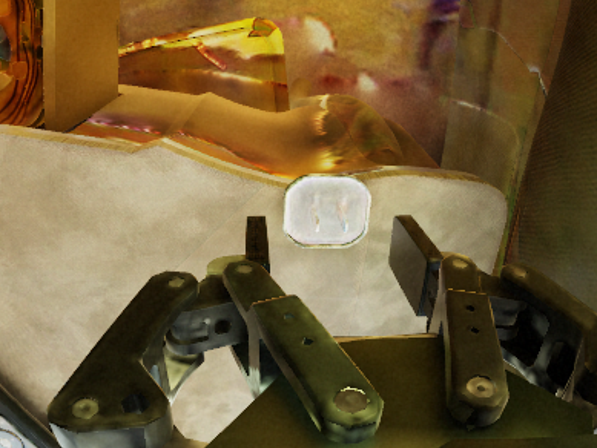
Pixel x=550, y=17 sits 40.1 centimetres from the camera.
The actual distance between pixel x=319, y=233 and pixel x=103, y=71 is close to 21.0 centimetres.
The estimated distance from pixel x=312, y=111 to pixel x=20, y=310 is 28.8 centimetres.
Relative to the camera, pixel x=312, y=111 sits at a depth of 40.1 centimetres.
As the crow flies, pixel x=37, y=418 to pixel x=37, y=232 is 14.5 centimetres.
